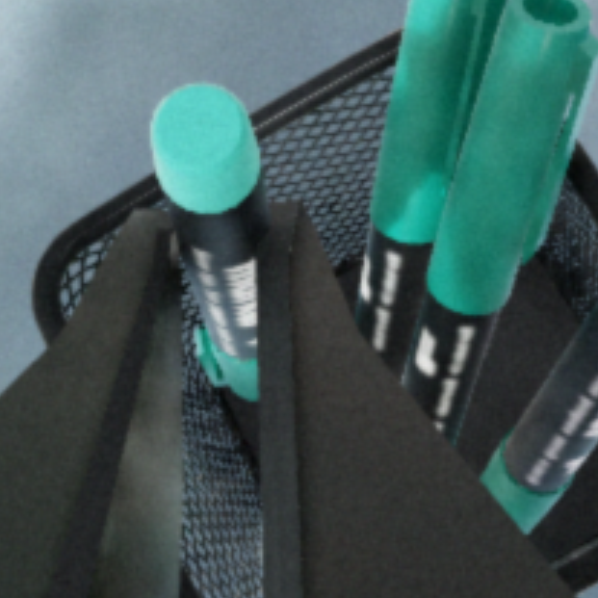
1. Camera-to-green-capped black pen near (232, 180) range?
Roughly 4.9 inches
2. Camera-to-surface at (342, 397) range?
Roughly 5.0 inches
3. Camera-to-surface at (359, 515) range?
Roughly 4.5 inches
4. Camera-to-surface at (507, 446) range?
Roughly 9.3 inches
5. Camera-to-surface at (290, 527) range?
Roughly 4.4 inches
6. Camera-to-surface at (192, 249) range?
Roughly 5.8 inches
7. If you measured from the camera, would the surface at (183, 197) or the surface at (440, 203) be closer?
The surface at (183, 197)
